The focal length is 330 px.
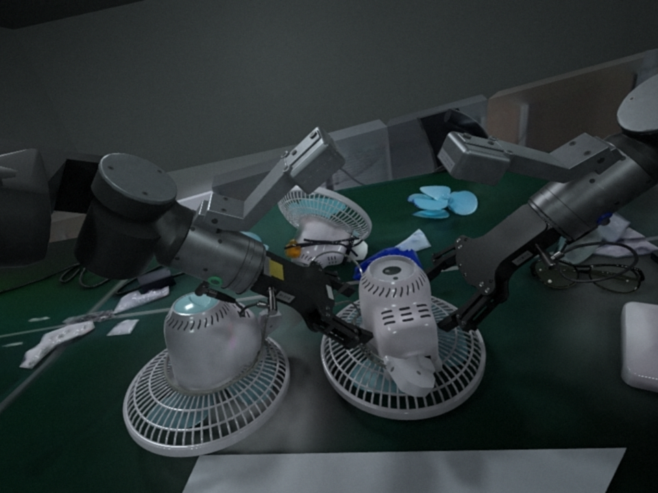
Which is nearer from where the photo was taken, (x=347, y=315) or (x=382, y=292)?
(x=382, y=292)

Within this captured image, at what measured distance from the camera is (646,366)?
36.0 cm

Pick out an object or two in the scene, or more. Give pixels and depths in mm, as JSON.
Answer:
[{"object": "white desk fan", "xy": [399, 285], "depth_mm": 368}, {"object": "light blue fan blade", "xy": [459, 203], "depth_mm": 842}]

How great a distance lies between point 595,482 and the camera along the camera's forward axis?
0.29 metres

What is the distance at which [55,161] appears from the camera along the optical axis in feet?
0.79

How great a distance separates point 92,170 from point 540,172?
373 mm

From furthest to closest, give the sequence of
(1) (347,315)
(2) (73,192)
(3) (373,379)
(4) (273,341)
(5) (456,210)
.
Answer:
(5) (456,210), (4) (273,341), (1) (347,315), (3) (373,379), (2) (73,192)

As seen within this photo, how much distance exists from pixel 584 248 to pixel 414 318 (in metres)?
0.43

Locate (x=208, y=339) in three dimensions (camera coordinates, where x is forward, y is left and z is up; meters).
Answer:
(0.383, 0.141, -0.110)

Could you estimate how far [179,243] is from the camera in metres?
0.27

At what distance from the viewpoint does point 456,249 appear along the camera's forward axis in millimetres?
394

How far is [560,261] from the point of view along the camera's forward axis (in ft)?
1.78

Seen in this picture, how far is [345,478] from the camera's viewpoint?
0.33 m

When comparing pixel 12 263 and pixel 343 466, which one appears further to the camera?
pixel 343 466

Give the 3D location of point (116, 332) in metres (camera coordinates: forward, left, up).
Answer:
(0.637, 0.417, -0.169)

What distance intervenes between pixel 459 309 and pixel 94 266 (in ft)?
1.15

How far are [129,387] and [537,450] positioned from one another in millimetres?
480

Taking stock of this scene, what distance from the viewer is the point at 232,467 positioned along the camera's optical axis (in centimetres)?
35.9
